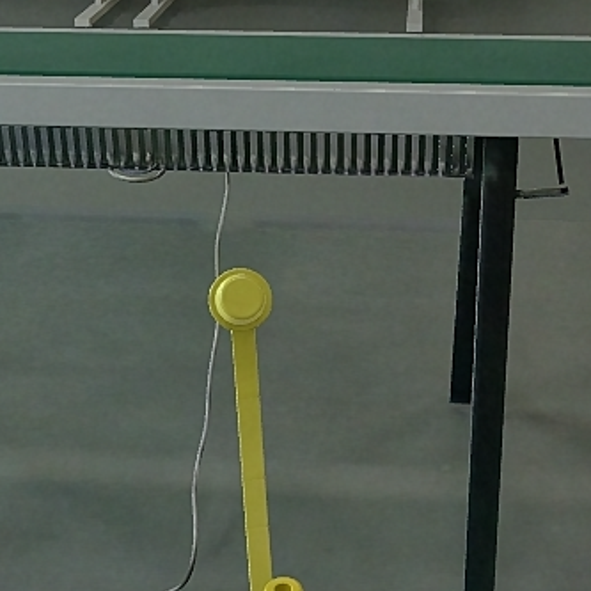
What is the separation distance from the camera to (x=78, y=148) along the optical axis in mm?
1320

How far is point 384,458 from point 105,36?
0.79 m

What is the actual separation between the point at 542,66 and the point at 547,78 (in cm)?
5.2

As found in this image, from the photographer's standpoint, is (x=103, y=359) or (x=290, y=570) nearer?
(x=290, y=570)

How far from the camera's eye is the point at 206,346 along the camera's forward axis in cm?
208.4

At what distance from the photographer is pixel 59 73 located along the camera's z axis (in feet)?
4.30

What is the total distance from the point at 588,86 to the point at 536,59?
0.357 feet

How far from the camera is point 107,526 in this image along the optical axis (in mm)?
1635

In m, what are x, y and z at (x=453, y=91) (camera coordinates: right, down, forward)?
(0.182, -0.235, 1.234)

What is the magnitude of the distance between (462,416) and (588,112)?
76.3 centimetres

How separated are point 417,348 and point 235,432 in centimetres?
42.2

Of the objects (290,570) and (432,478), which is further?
(432,478)

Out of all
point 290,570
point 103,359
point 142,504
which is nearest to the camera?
point 290,570

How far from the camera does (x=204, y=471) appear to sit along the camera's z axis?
1.75 meters

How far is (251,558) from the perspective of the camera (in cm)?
23.4

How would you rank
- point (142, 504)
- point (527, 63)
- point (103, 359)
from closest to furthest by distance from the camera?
point (527, 63) < point (142, 504) < point (103, 359)

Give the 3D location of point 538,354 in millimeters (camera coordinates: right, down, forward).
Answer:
(457, 109, 2036)

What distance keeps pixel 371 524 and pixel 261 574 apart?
1424mm

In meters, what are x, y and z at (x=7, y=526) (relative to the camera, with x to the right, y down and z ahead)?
(-0.426, 0.341, 1.641)

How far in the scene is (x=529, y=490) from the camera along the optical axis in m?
1.68

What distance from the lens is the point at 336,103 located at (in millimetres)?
1255

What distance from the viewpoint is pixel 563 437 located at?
1803 millimetres
